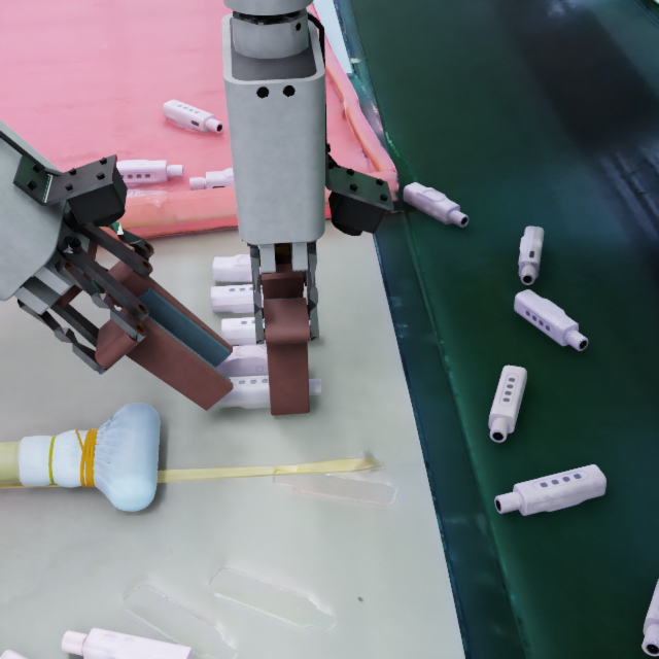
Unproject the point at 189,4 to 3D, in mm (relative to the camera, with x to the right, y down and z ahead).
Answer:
(-136, -316, 1138)

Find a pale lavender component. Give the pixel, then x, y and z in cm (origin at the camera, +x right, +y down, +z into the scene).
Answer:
(208, 122), at (-9.2, -15.8, 89.3)

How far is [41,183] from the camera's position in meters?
0.56

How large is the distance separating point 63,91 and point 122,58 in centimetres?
8.0

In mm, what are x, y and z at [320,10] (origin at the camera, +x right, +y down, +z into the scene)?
(-9, -313, 1149)

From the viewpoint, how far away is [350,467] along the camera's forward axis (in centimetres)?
60.2

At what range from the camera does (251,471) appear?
23.66 inches

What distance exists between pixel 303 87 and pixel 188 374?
176 mm

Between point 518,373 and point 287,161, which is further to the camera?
point 518,373

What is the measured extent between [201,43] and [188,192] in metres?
0.31

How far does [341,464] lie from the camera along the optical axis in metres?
0.60

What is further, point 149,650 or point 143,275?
point 143,275

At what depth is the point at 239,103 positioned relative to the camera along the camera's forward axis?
498mm

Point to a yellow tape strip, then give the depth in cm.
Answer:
(363, 463), 60.4 cm

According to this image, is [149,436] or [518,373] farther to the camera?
[518,373]

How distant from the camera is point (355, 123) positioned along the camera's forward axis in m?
0.89

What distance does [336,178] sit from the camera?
1.860 feet

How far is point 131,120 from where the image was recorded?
921mm

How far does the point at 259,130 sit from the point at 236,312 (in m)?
0.23
